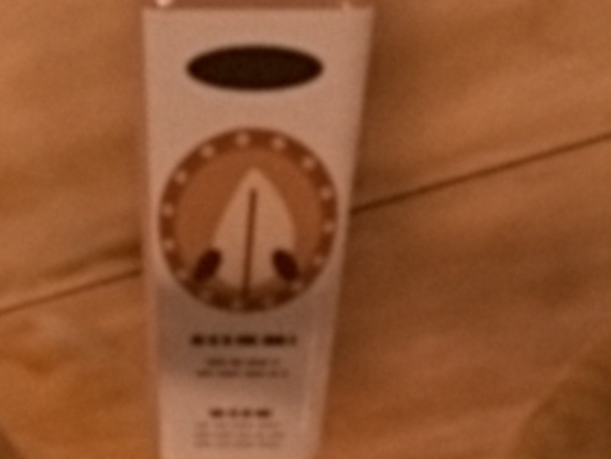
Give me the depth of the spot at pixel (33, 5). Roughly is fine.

about 18 centimetres

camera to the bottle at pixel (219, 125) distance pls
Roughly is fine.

about 15 centimetres

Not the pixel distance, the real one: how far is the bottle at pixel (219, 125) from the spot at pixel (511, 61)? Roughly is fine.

about 11 centimetres

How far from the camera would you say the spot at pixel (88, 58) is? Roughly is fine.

about 19 centimetres

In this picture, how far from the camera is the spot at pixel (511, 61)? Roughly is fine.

about 21 centimetres

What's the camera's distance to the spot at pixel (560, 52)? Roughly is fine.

about 21 centimetres

